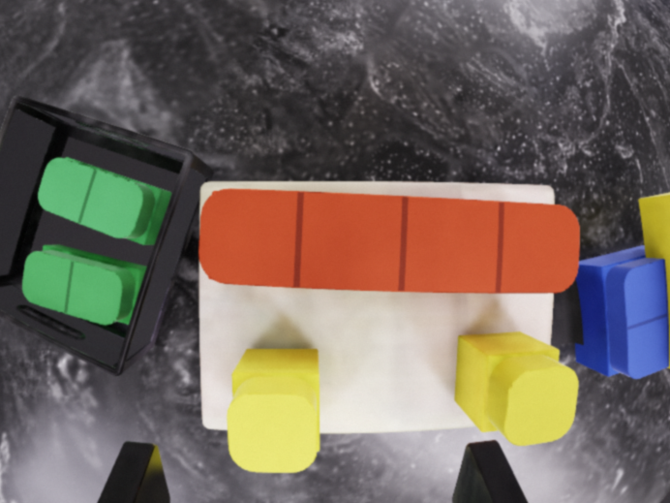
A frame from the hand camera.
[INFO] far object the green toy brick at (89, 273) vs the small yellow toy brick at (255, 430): The green toy brick.
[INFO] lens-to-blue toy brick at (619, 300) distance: 0.21 meters.
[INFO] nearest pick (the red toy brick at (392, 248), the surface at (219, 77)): The red toy brick at (392, 248).
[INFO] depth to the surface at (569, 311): 0.26 meters.
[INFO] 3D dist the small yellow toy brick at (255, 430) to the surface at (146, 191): 0.13 meters.
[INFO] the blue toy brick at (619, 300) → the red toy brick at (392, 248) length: 0.15 meters.
